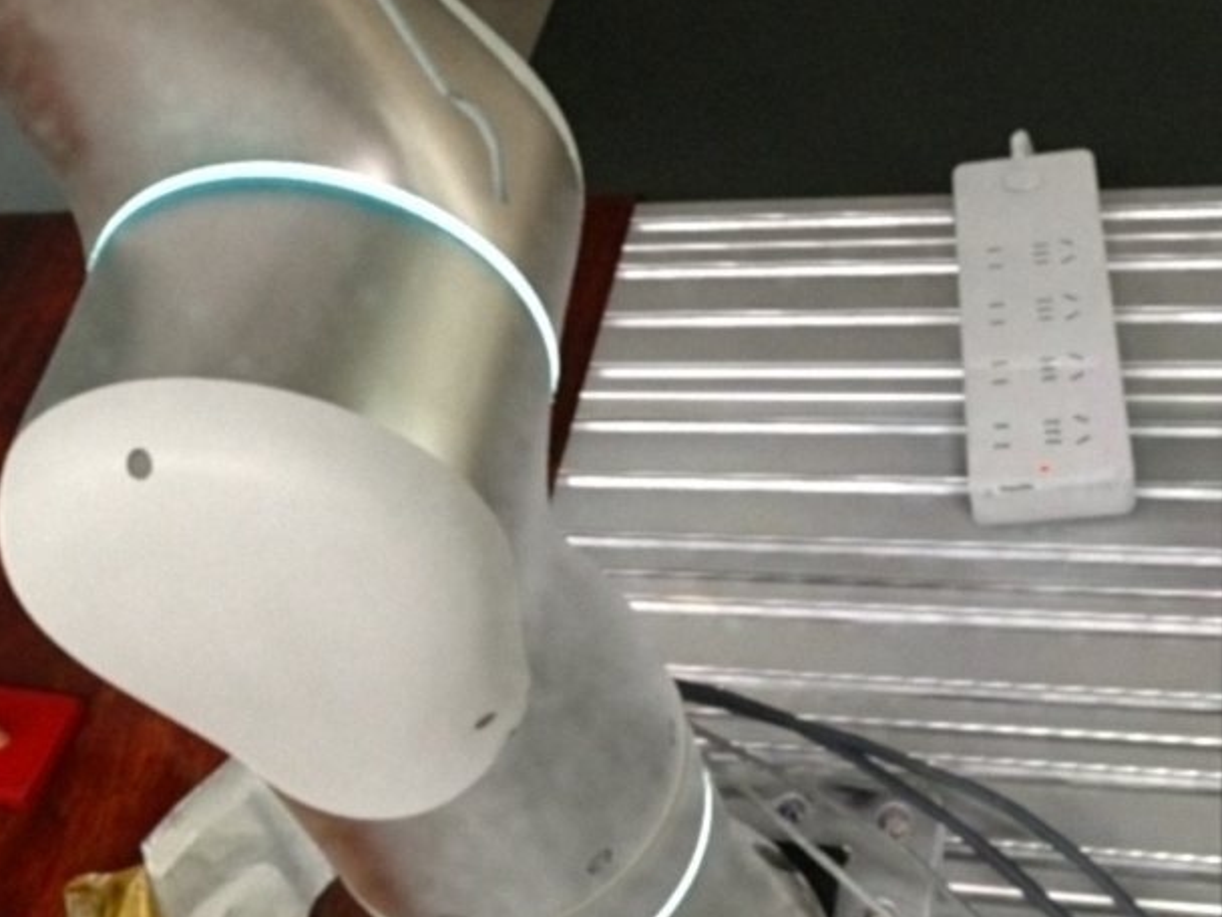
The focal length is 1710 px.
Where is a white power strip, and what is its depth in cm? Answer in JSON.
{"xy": [1013, 270], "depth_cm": 91.4}
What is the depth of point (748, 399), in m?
0.939
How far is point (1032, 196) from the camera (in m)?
0.948
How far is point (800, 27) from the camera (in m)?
1.241
